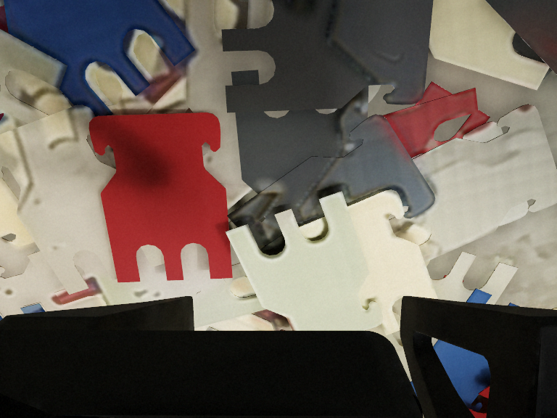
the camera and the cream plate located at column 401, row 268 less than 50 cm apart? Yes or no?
Yes.
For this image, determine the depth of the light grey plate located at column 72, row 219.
Somewhere near 21.5 cm.
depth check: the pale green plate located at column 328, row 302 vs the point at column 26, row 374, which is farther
The pale green plate located at column 328, row 302 is farther.
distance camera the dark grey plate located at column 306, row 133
Looks like 20.1 cm.
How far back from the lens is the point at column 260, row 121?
19.7 cm, roughly.
